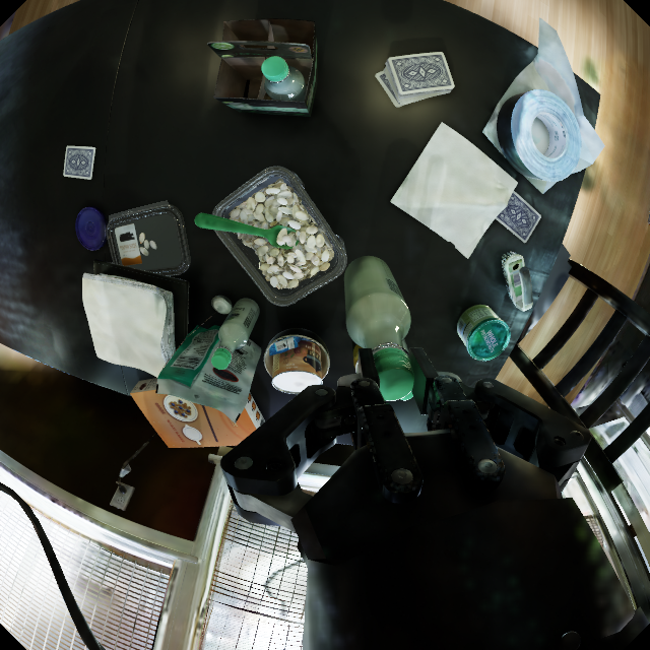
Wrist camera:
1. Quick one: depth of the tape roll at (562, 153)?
around 32.8 cm
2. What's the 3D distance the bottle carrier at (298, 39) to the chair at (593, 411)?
around 103.2 cm
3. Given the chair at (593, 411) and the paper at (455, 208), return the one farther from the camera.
the chair
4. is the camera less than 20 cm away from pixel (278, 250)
no
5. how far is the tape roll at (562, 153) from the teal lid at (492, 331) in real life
around 33.6 cm
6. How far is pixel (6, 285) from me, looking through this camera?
around 51.5 cm
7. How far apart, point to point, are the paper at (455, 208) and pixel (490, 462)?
around 45.5 cm
